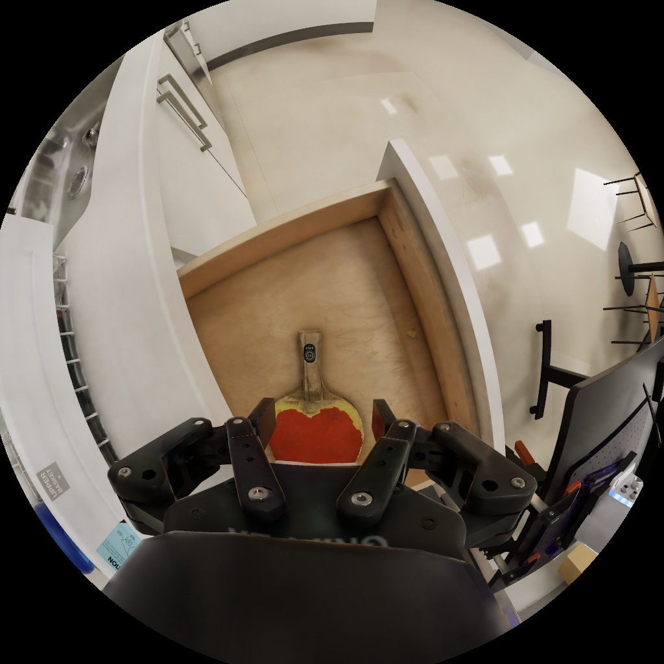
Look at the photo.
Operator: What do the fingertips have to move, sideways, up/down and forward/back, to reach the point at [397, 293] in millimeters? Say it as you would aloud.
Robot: one hundred millimetres to the right, ninety-one millimetres up, one hundred eighty-nine millimetres forward
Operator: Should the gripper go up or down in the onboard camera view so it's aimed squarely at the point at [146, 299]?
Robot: up
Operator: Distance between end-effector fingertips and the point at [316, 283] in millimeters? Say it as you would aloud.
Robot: two hundred eighteen millimetres
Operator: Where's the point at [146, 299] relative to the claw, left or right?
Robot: left
